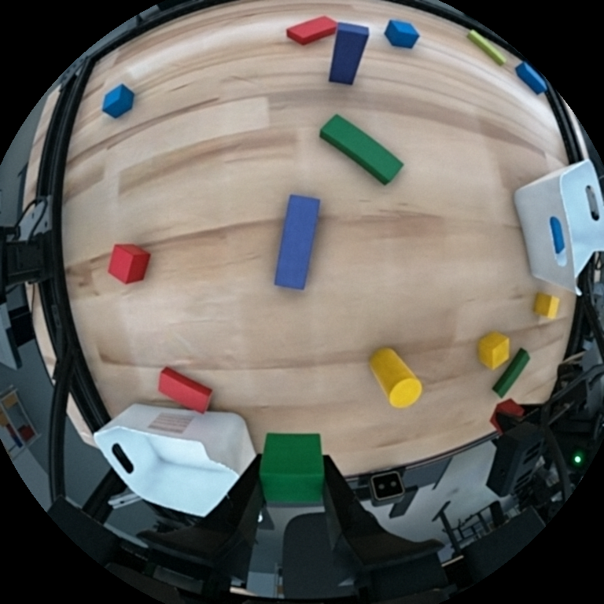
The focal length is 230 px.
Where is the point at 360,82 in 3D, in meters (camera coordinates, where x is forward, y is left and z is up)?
(0.153, -0.061, 0.228)

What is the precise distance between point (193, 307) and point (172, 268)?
44 mm

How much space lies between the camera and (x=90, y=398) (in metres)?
0.214

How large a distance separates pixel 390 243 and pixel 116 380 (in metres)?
0.372

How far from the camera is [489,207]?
180 mm

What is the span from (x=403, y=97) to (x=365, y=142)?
96 mm

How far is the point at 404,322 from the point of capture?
0.682 feet

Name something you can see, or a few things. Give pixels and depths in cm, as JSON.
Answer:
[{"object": "white bin", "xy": [174, 451], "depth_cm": 25.0}, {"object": "green cube", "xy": [281, 473], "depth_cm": 8.4}, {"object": "yellow cube", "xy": [499, 352], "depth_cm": 18.7}, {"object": "red long block", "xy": [303, 44], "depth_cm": 13.6}, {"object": "green long block", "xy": [518, 362], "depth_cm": 21.0}]

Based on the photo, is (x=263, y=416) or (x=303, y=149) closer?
(x=303, y=149)

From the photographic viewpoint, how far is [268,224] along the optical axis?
188 mm

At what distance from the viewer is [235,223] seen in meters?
0.188

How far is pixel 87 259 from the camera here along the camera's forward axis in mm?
191

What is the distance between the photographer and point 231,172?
177 mm

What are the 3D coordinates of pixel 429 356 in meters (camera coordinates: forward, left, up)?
(0.217, -0.138, -0.059)

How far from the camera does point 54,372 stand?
0.531 ft

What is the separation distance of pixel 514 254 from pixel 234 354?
34.8 centimetres

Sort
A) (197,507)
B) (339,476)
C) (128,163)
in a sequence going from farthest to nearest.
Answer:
1. (197,507)
2. (128,163)
3. (339,476)
